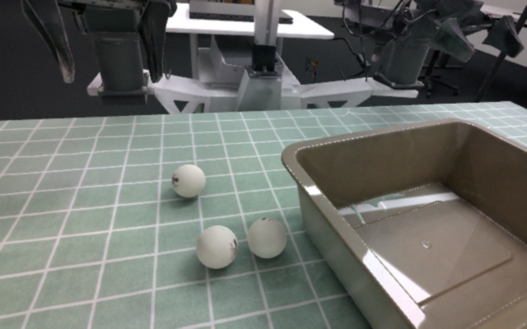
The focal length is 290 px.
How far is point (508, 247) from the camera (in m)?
0.335
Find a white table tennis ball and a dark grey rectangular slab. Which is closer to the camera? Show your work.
White table tennis ball: at (187, 176), depth ≈ 33.6 cm
Dark grey rectangular slab: at (232, 11), depth ≈ 91.4 cm
Depths: 33.6 < 91.4
Answer: white table tennis ball
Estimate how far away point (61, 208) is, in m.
0.328
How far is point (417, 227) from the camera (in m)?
0.347
